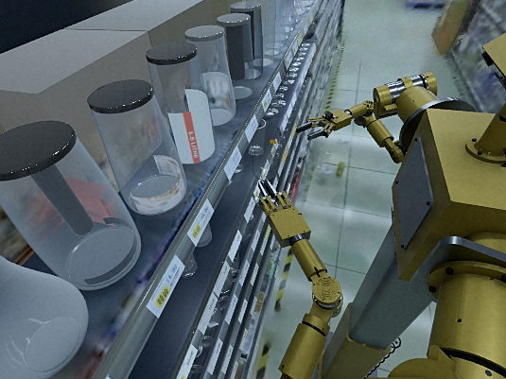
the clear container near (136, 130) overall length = 236 millimeters
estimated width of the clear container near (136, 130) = 110 millimeters
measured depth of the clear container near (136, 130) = 421 millimeters
